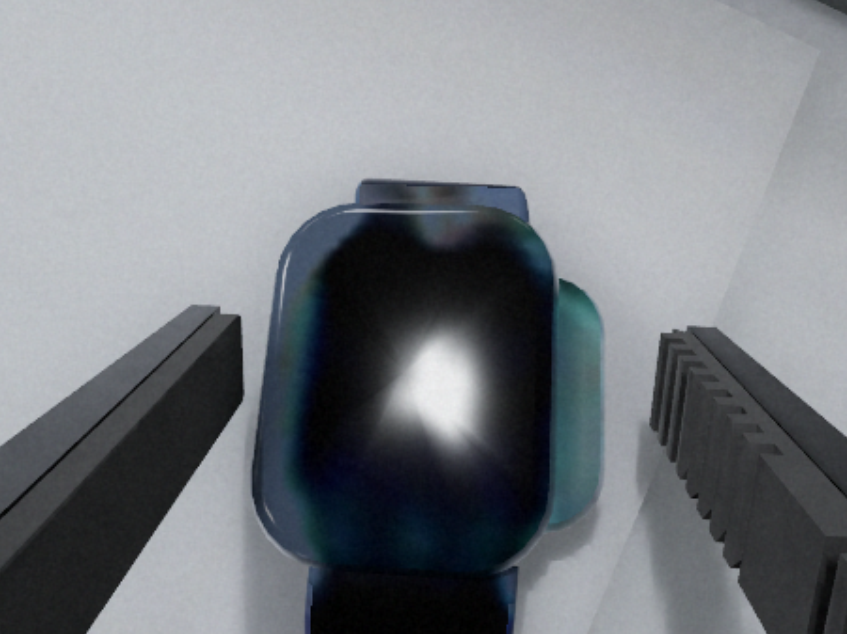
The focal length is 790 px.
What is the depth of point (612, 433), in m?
0.120
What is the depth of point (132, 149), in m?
0.131
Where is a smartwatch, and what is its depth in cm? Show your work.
Pixel: (411, 300)
Opposite edges: (252, 447), (605, 447)
Size in pixels = 605 - 252 = 353 px
True size ~ 4.4 cm
Distance from the camera = focal length * true size / size in pixels = 790 * 4.4 / 353 = 9.8 cm
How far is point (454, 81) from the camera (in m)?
0.136
